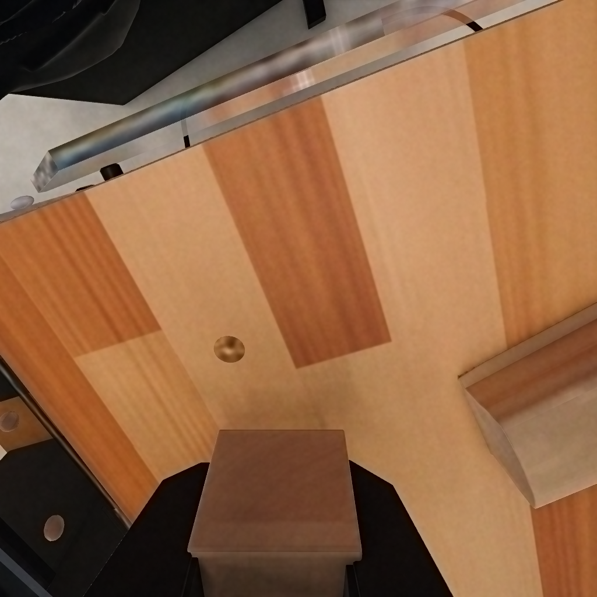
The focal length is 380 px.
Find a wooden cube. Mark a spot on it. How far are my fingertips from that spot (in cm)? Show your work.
Where the fingertips would meet: at (281, 502), depth ≈ 8.7 cm
Wooden cube: at (281, 543), depth ≈ 6.4 cm
Forward = object depth − fingertip depth = 6.4 − 8.7 = -2.3 cm
Right of the fingertips ≈ 0.1 cm
Down from the fingertips ≈ -0.5 cm
Total distance = √(forward² + right² + down²) = √((-2.3)² + 0.1² + (-0.5)²) = 2.4 cm
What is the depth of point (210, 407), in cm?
11.9
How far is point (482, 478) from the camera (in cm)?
13.0
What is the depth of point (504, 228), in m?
0.095
